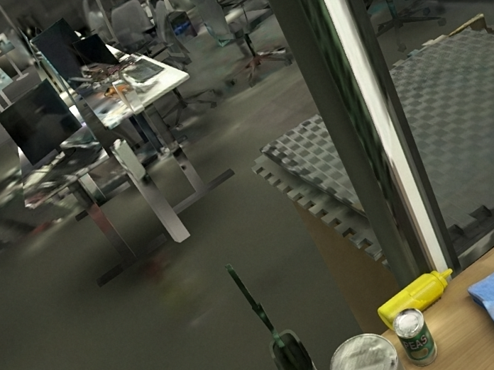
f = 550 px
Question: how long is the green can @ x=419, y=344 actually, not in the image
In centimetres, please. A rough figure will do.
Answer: It's about 8cm long.

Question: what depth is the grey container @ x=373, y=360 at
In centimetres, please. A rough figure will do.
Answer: I'd estimate 72cm.

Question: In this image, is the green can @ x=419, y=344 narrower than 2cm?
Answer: No

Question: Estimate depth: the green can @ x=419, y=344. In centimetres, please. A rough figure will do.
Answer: 72cm.

